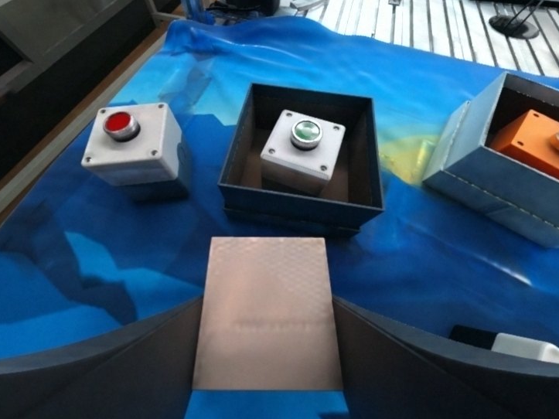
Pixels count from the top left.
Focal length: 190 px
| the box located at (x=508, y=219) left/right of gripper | right |
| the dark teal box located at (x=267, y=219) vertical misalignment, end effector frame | down 2.1 centimeters |
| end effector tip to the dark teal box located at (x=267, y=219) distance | 11.3 centimeters |
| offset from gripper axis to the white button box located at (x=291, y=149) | right 2.5 centimeters, then up 5.6 centimeters |
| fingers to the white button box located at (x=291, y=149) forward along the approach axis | 11.6 centimeters |
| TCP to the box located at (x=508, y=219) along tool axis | 11.9 centimeters |
